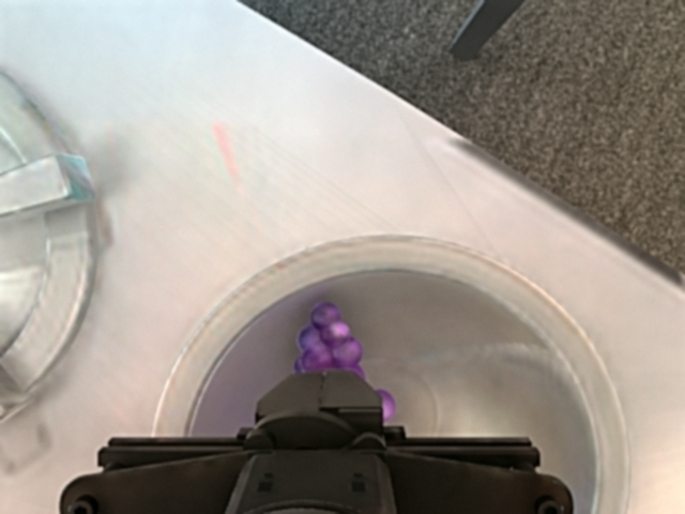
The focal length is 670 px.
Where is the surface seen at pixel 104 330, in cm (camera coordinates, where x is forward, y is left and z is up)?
(22.2, 7.9, -2.4)

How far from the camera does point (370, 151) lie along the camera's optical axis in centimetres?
21.8

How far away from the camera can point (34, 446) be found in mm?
224

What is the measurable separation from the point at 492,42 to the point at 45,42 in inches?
22.61

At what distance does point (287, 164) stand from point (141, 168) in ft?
0.156

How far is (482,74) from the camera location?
2.323 feet

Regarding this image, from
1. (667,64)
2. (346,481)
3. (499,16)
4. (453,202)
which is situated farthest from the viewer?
(667,64)

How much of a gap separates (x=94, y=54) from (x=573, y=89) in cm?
60.1

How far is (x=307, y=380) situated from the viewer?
181 mm

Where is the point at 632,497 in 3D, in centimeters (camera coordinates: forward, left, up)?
(22.5, -9.7, -8.1)

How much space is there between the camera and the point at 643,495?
22.5 centimetres

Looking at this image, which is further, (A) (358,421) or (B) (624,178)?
(B) (624,178)

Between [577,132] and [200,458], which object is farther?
[577,132]

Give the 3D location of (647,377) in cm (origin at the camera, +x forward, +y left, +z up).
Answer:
(22.2, -10.1, -4.0)

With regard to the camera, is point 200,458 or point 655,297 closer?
point 200,458

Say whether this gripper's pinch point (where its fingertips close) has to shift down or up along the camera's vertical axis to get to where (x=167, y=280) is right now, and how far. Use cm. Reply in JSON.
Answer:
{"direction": "up", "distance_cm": 3.6}

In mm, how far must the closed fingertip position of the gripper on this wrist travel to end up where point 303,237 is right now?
56

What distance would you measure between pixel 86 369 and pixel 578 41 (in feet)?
2.114

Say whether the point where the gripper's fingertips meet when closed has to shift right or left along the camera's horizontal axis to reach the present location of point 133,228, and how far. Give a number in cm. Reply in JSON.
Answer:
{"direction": "left", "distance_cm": 6.3}

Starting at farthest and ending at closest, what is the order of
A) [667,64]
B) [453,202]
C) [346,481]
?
[667,64], [453,202], [346,481]

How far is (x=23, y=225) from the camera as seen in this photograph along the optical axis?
0.718ft

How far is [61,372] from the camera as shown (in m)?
0.222

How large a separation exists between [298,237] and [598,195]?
1.896 ft

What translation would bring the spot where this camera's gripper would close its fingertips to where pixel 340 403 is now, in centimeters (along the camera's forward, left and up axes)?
(-4.4, -0.5, 1.0)

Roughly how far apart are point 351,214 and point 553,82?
56.3cm

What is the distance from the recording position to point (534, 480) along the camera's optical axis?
0.131m

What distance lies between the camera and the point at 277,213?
0.219 m
